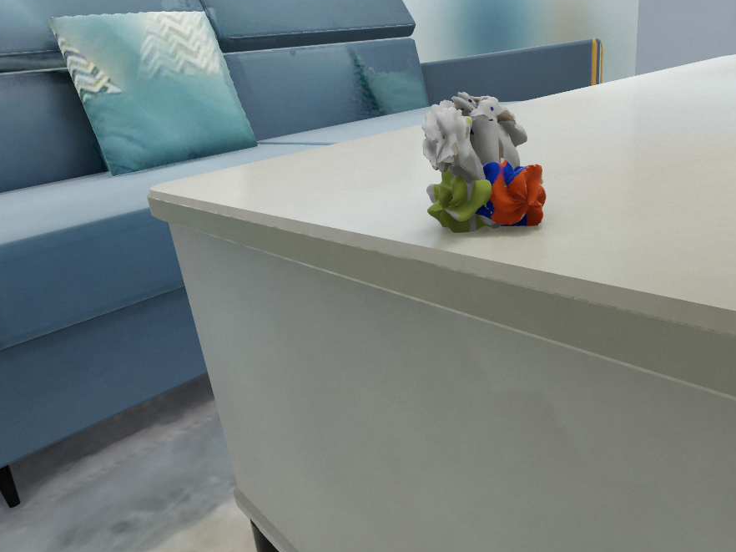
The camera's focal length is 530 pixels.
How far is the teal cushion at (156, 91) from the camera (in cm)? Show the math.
Real size ≈ 37.0 cm
Endpoints: (126, 13), (183, 161)
Size in the image = √((183 − 126)² + (161 − 13)²) = 159 px
Distance from the camera = focal length × real size / size in the image = 530 × 37.0 / 159 = 123.3 cm
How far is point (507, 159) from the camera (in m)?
0.195
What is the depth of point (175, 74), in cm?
129.6
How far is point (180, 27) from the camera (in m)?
1.334
